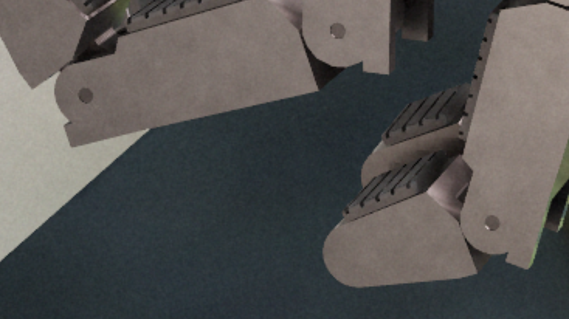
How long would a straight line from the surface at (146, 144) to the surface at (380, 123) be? 0.07 metres.
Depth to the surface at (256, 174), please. 1.20 metres.
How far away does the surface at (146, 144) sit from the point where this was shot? 1.21 metres.
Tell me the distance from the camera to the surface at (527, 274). 1.17 metres.
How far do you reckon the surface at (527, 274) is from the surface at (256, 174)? 0.09 metres.
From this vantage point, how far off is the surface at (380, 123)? 1.23 metres.
